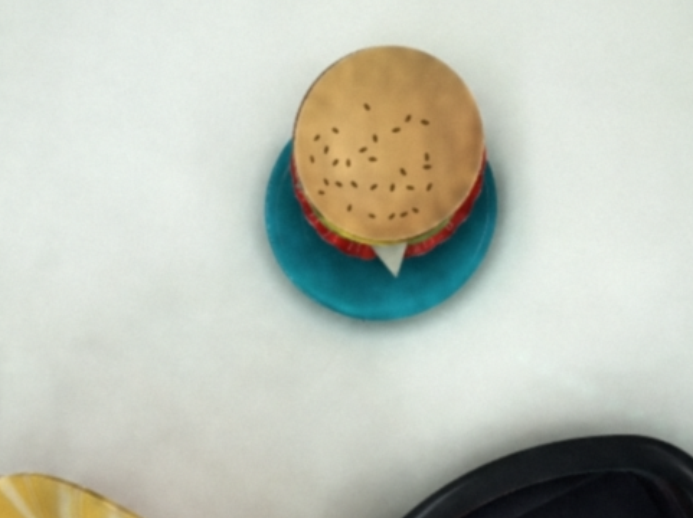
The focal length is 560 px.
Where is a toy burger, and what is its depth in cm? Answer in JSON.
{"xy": [391, 137], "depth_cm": 18.6}
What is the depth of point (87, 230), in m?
0.27
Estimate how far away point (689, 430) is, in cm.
23.7
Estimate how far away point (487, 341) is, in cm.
24.8
